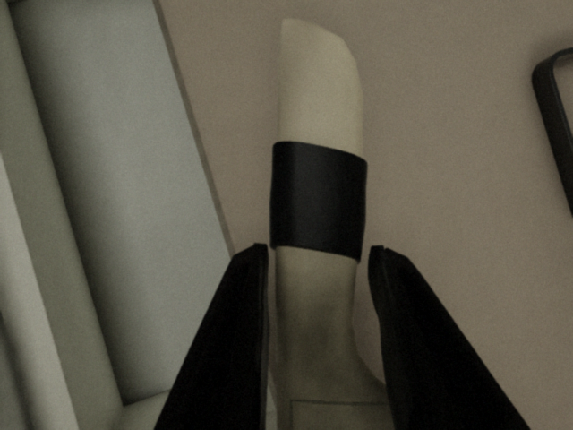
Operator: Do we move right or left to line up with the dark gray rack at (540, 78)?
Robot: Right
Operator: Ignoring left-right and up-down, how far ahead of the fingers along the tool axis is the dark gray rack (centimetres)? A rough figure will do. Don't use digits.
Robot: Eleven centimetres
